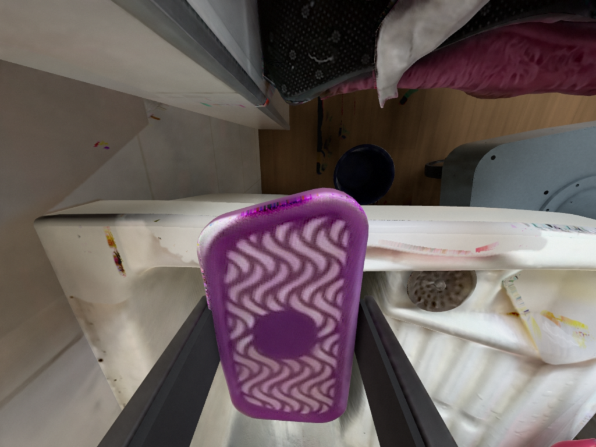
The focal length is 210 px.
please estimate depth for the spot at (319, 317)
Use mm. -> 87 mm
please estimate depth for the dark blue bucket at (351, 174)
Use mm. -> 923 mm
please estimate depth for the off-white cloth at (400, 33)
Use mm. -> 186 mm
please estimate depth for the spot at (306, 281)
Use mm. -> 81 mm
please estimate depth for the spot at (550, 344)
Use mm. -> 202 mm
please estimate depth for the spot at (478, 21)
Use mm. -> 197 mm
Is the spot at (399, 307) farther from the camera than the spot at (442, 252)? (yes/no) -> Yes
